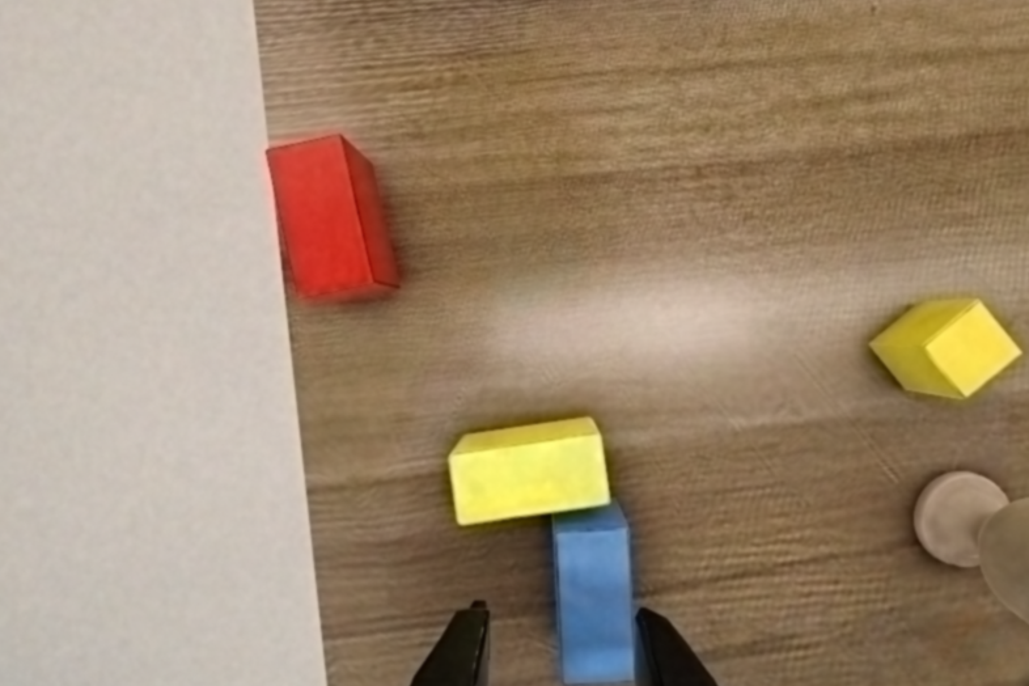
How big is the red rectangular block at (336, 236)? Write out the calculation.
Real size ≈ 6.4 cm
Opposite edges: (315, 138), (350, 299)
Size in pixels = √((350 - 315)² + (299 - 138)²) = 165 px
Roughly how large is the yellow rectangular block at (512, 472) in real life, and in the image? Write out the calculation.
Real size ≈ 6.1 cm
Opposite edges: (451, 481), (604, 460)
Size in pixels = √((604 - 451)² + (481 - 460)²) = 154 px
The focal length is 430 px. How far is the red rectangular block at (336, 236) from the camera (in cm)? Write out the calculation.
Distance from the camera = focal length × real size / size in pixels = 430 × 6.4 / 165 = 16.7 cm
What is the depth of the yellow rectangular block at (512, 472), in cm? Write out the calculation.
Distance from the camera = focal length × real size / size in pixels = 430 × 6.1 / 154 = 17.0 cm
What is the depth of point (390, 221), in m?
0.197
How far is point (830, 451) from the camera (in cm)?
19.8
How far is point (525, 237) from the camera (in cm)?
19.7
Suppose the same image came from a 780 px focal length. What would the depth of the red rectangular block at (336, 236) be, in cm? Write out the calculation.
Distance from the camera = focal length × real size / size in pixels = 780 × 6.4 / 165 = 30.3 cm
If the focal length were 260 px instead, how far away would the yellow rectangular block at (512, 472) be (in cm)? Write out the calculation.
Distance from the camera = focal length × real size / size in pixels = 260 × 6.1 / 154 = 10.3 cm
